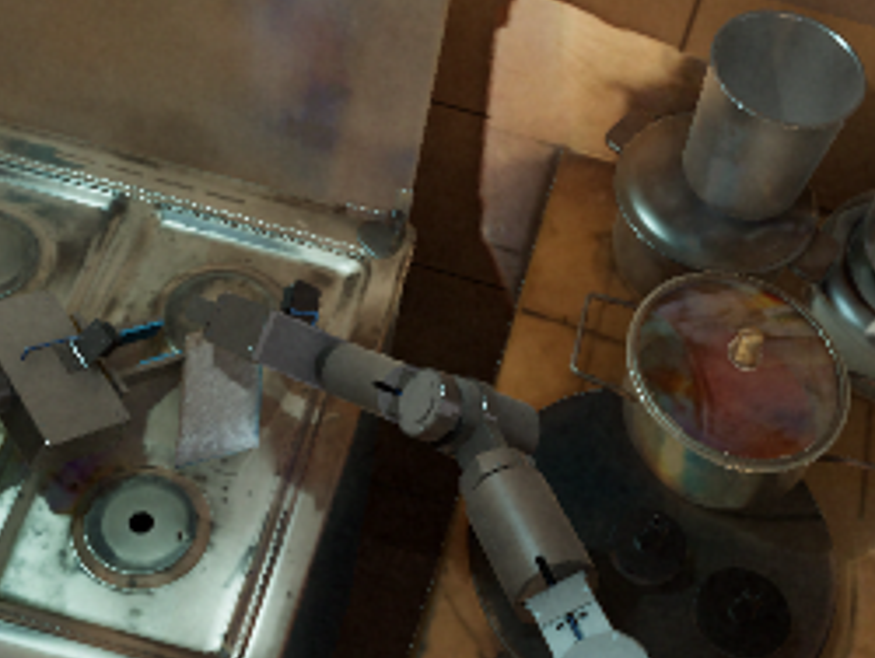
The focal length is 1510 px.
Width of the glass lid at (747, 334) please. Measure in cm. -> Roughly 19 centimetres.
What is the depth value of the glass lid at (747, 334) (cm)? -> Roughly 124 centimetres.
